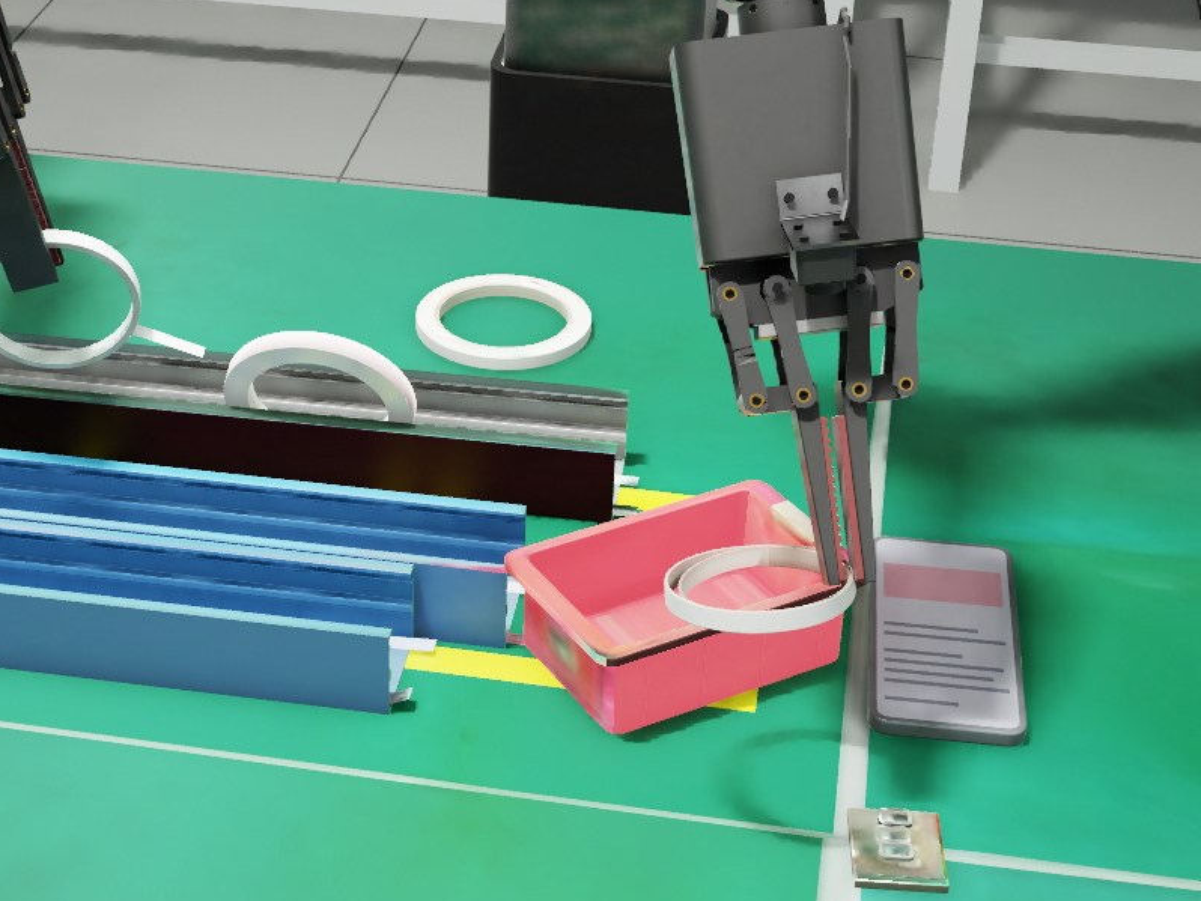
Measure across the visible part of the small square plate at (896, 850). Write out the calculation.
Real size ≈ 4.0 cm
Endpoints: (850, 850), (943, 850)
Size in the image = 943 − 850 = 93 px
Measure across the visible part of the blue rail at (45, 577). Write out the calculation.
Real size ≈ 7.4 cm
Endpoints: (35, 672), (52, 525)
Size in the image = √((52 − 35)² + (672 − 525)²) = 148 px
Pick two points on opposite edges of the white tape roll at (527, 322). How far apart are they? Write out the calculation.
Real size ≈ 10.4 cm
Endpoints: (415, 322), (591, 322)
Size in the image = 591 − 415 = 176 px
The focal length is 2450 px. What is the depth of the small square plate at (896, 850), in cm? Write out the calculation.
Depth = focal length × real size / size in the image = 2450 × 4.0 / 93 = 105.4 cm
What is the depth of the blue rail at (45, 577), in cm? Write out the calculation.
Depth = focal length × real size / size in the image = 2450 × 7.4 / 148 = 122.5 cm
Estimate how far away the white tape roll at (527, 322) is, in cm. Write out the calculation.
Depth = focal length × real size / size in the image = 2450 × 10.4 / 176 = 144.8 cm
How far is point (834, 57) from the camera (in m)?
1.016
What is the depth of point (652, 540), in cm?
120.2
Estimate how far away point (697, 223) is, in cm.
102.4
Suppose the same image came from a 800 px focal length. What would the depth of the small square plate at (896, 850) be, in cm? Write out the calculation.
Depth = focal length × real size / size in the image = 800 × 4.0 / 93 = 34.4 cm
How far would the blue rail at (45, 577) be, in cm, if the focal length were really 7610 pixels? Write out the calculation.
Depth = focal length × real size / size in the image = 7610 × 7.4 / 148 = 380.5 cm
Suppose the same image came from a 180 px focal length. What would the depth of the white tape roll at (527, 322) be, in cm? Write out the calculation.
Depth = focal length × real size / size in the image = 180 × 10.4 / 176 = 10.6 cm
